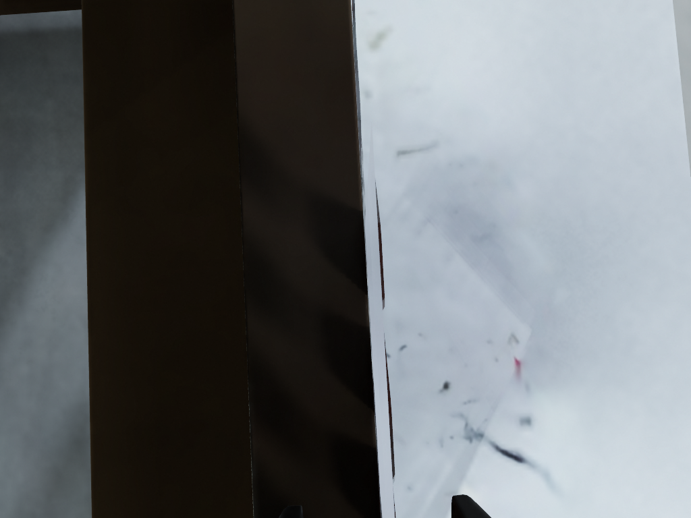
(1) Compute the norm of the vector from the spot at (x=132, y=82) to the spot at (x=273, y=20). I need it in cm. A rough figure will do.
Solution: 8 centimeters.
(2) From where this photo was taken, how far away is the spot at (x=132, y=82), in cm? A rough figure will do.
Solution: 20 centimeters.
(3) Using depth, how far is the spot at (x=185, y=359) from the spot at (x=343, y=40), in cm? A rough figure will do.
Solution: 12 centimeters.
(4) Can you measure the spot at (x=204, y=387) to the spot at (x=182, y=308), in cm? A rough figure will do.
Solution: 3 centimeters.
(5) distance from camera to the spot at (x=185, y=359), in cm? A rough figure will do.
Solution: 19 centimeters.
(6) Of the spot at (x=343, y=40) and the spot at (x=125, y=85), which is a longer way from the camera?
Solution: The spot at (x=125, y=85).
